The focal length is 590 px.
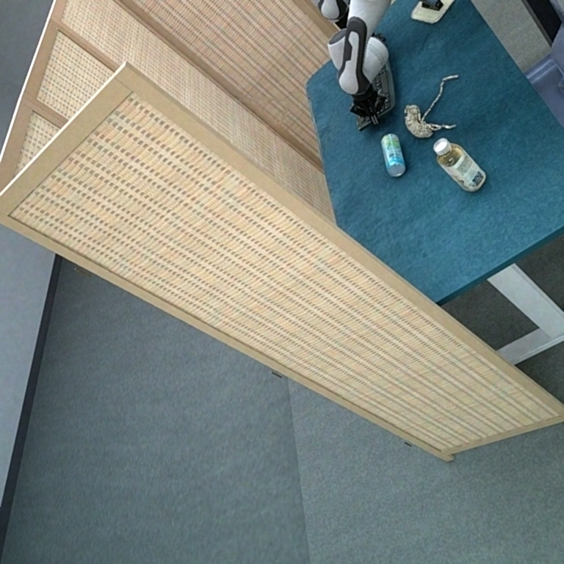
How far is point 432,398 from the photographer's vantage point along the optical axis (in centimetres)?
181.6

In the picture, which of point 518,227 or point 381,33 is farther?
point 381,33

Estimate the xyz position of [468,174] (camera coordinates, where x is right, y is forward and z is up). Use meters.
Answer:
(0.501, 1.593, 0.288)

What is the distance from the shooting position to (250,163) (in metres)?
1.102

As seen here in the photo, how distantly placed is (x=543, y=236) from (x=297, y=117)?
1.674 metres

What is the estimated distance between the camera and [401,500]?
7.354ft

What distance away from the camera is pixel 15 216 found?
4.042 ft

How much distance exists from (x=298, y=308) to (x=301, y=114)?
1634 mm

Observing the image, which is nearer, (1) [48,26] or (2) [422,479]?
(1) [48,26]

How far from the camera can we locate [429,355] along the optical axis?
1.625 meters

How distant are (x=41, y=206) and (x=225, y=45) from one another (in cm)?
161.0

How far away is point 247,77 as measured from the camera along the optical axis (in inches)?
104.91

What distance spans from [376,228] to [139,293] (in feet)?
2.612

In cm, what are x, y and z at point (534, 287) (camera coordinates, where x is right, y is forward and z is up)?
(79.2, 186.6, -1.7)

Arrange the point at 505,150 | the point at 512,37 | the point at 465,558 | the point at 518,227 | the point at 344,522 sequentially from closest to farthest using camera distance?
the point at 518,227
the point at 505,150
the point at 465,558
the point at 344,522
the point at 512,37

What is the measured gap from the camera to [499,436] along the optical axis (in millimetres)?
2005

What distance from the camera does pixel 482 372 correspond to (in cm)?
169.0
